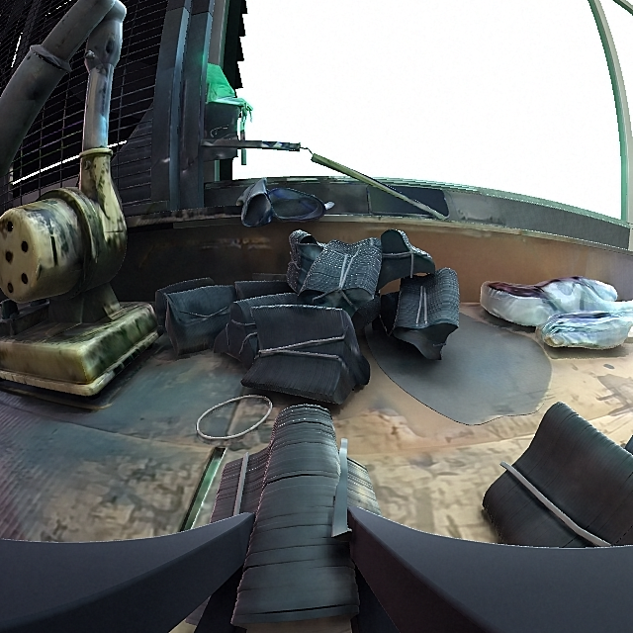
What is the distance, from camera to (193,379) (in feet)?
0.97

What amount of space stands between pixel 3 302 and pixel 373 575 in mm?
442

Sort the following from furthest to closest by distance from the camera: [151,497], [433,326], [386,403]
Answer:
[433,326] > [386,403] > [151,497]

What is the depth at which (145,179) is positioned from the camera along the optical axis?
59.7 centimetres

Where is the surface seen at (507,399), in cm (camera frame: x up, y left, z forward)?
(-7.7, -17.9, 24.5)

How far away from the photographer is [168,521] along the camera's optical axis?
13.6cm

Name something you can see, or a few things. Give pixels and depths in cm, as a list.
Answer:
- stained yellow-green machine (58,258): 21.7 cm

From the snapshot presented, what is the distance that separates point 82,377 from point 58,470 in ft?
0.32

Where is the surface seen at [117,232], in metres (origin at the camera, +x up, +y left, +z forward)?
(0.095, 0.226, 0.292)

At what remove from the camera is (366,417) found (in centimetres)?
23.9

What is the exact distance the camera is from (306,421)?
9.5 centimetres

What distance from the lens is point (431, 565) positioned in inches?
0.82

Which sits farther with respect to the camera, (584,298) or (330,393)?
(584,298)

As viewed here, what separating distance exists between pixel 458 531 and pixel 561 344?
1.047 feet

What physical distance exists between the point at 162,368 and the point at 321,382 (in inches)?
7.47

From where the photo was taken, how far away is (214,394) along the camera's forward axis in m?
0.27

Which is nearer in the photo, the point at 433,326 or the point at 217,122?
the point at 433,326

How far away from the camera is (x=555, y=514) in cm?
9.0
